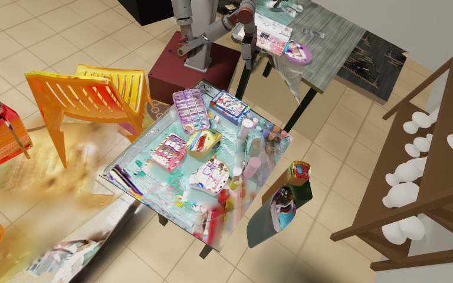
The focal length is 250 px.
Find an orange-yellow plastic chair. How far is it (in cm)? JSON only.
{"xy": [48, 103], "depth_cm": 125.9}
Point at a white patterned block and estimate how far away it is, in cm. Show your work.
Location: (213, 184)
Opposite edges: (204, 190), (215, 159)
Size in the image = sqrt((215 - 204)**2 + (190 - 159)**2) = 33 px
Physical size ~ 16.2 cm
Distance from the camera = focal length * physical size / size in the image = 250 * 16.2 / 33 = 122.7 cm
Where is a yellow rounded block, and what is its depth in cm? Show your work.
Location: (199, 145)
Opposite edges: (188, 154), (214, 129)
Size in the image = sqrt((214 - 188)**2 + (154 - 129)**2) = 36 px
Physical size ~ 17.9 cm
Distance from the camera = focal length * physical size / size in the image = 250 * 17.9 / 36 = 124.3 cm
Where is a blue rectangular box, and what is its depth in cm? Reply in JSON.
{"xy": [220, 101], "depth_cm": 141.0}
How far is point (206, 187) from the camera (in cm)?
113.9
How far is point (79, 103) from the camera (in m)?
1.263
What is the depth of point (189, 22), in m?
1.148
